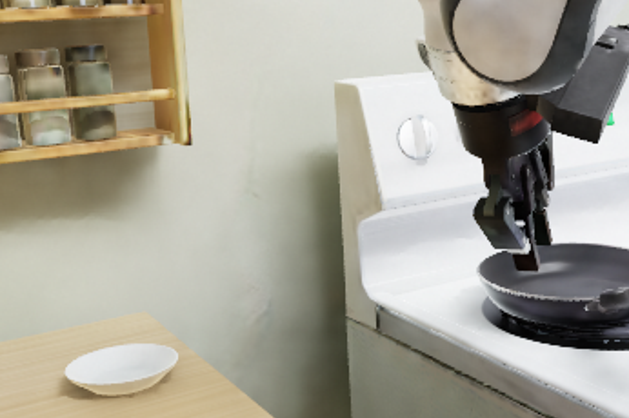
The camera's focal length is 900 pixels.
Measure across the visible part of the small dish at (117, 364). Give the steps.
Real span ≈ 9.3 cm
Edges: (67, 376), (176, 363)
Apparent span = √((176 - 67)² + (376 - 363)²) = 110 px
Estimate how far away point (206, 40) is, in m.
1.016
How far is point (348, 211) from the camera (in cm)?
102.6
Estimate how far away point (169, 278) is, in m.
1.035
